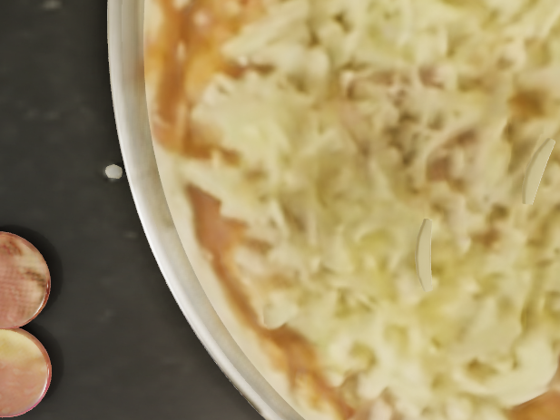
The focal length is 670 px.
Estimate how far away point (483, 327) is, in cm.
21.7
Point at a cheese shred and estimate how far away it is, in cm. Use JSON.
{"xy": [426, 252], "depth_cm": 20.9}
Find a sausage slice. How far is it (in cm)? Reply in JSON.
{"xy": [14, 358], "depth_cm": 24.0}
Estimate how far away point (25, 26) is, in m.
0.215
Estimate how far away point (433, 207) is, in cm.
21.3
